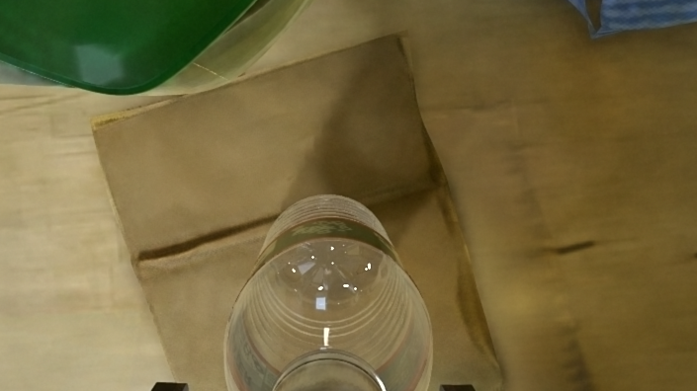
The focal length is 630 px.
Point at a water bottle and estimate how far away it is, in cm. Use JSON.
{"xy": [360, 302], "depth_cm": 16.5}
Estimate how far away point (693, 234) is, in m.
0.336
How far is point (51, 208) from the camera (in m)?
0.335
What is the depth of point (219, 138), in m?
0.331
